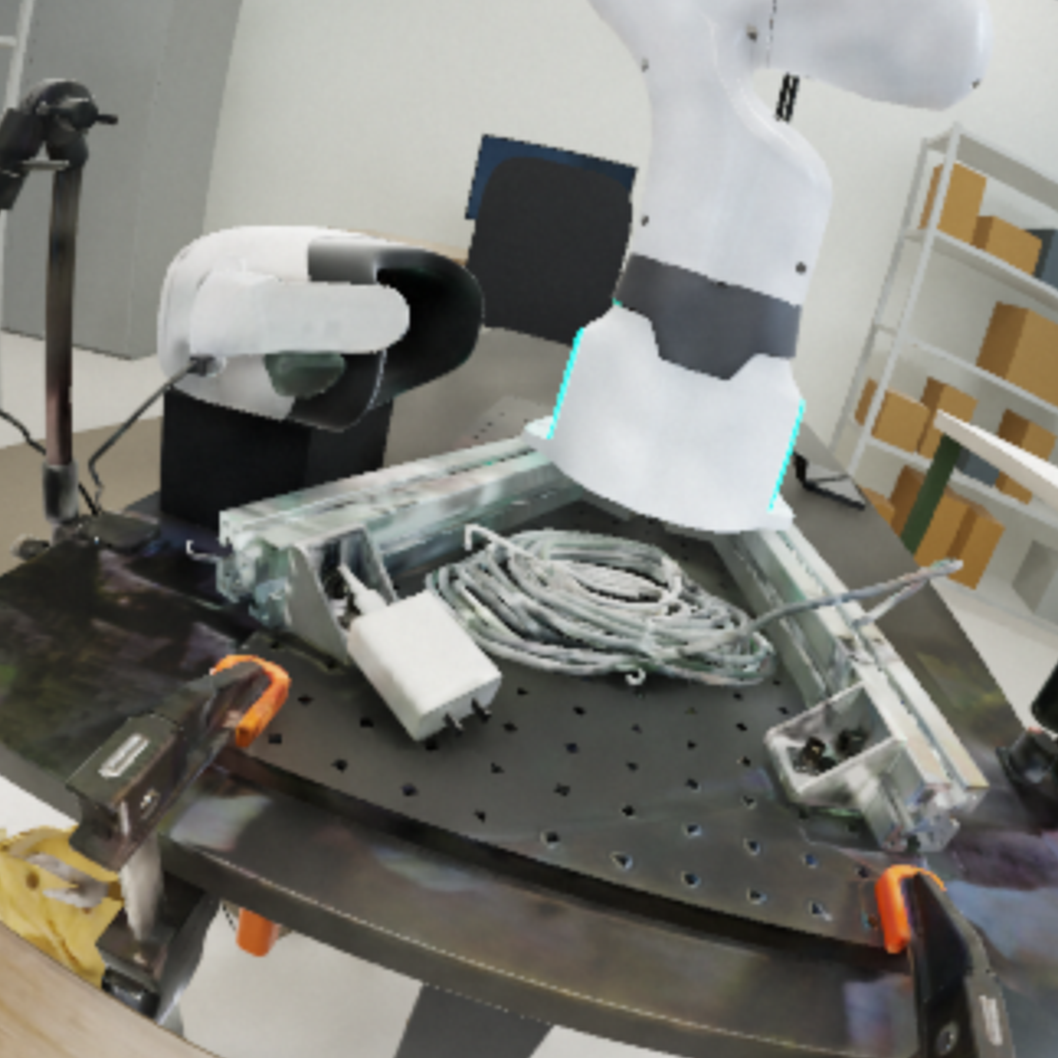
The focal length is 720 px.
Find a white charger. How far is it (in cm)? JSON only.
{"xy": [417, 679], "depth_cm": 25.3}
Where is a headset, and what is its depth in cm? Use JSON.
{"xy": [263, 332], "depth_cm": 28.2}
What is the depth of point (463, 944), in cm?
20.0
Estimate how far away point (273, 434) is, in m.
0.35
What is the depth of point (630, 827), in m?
0.24
